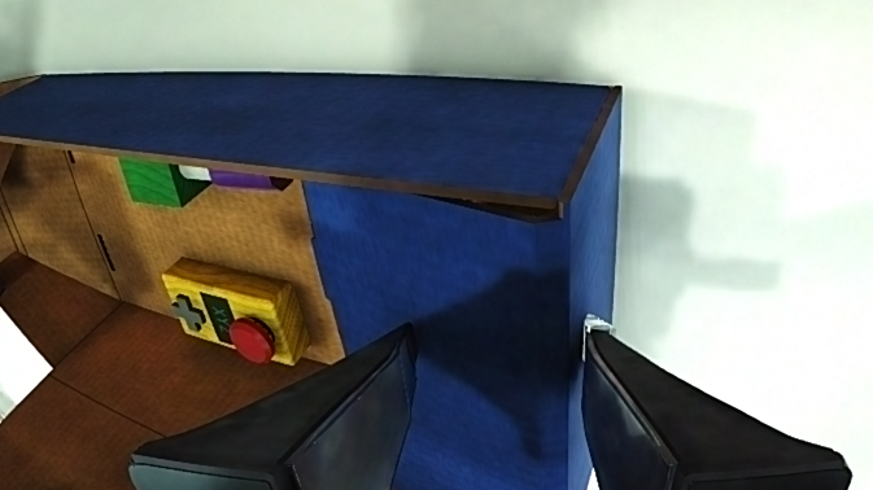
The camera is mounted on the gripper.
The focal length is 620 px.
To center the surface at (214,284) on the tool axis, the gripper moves 5.2 inches left and 1.5 inches down.
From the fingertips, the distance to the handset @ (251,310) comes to 5.7 inches.
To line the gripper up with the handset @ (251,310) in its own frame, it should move 4.4 inches left and 1.8 inches down.
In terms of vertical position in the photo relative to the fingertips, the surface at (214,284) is further up.
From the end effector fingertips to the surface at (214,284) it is 6.4 inches.
